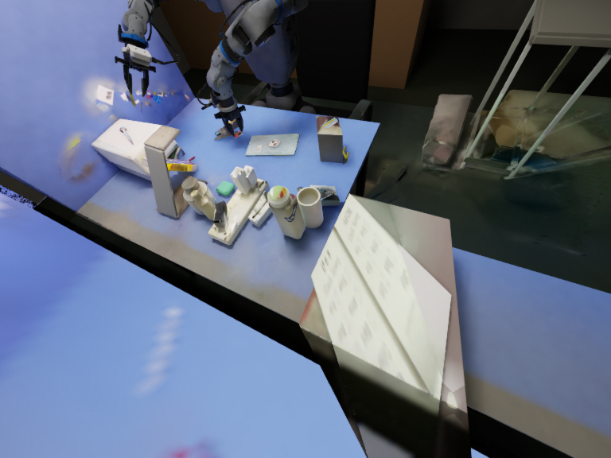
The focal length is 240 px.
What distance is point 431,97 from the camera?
1939 mm

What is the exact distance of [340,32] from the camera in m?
1.139

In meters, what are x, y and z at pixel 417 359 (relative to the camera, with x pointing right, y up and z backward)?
(0.167, -0.195, -0.355)

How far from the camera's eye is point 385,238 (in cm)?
45.8

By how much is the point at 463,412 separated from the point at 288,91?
1.049 m

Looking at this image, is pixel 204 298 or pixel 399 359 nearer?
pixel 399 359

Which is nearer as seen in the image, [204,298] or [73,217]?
[204,298]

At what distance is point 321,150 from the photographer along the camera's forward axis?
706mm

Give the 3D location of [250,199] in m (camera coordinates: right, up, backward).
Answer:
(-0.159, 0.086, -0.675)

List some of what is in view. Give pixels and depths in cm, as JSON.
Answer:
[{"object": "large carton", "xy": [359, 341], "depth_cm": 37.7}, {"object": "small box", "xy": [334, 149], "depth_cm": 68.8}, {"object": "long cream-white block", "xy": [240, 208], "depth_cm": 66.1}, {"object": "light grey sheet", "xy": [289, 143], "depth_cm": 80.1}, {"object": "stand", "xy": [169, 203], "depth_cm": 68.0}]

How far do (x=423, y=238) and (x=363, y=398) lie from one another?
291mm

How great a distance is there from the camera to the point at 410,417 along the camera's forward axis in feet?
1.062

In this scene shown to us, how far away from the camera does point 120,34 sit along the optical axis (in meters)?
0.646

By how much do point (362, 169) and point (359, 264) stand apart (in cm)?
52.3

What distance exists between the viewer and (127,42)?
65.7cm

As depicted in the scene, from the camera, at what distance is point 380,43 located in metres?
1.833

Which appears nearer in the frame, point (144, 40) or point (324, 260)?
point (324, 260)

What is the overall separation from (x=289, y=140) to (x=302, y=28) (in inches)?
31.90
